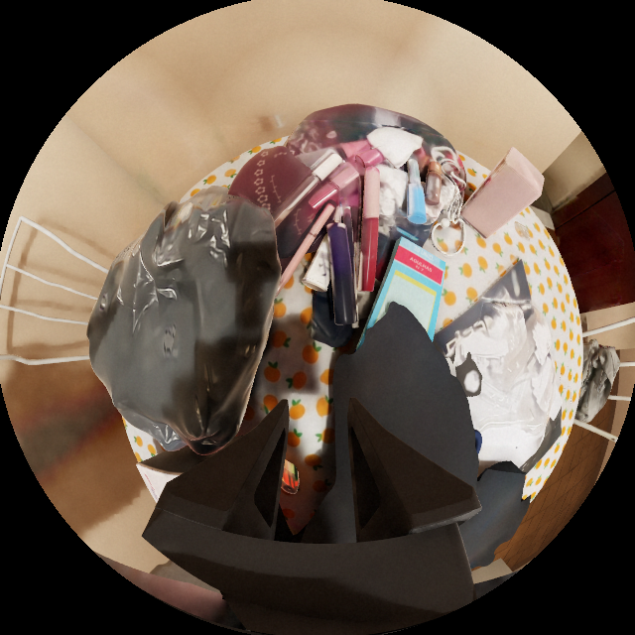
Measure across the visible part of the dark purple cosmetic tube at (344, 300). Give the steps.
True span ≈ 5.9 cm
Edges: (341, 260), (346, 324)
Span in pixels = √((346 − 341)² + (324 − 260)²) = 64 px
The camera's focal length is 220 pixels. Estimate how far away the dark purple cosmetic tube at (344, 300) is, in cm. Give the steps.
Depth = focal length × true span ÷ span in pixels = 220 × 5.9 ÷ 64 = 20.3 cm
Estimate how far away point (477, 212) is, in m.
0.209
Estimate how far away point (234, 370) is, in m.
0.152
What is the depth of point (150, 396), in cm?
15.0
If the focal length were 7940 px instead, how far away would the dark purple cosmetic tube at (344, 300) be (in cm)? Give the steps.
Depth = focal length × true span ÷ span in pixels = 7940 × 5.9 ÷ 64 = 732.0 cm
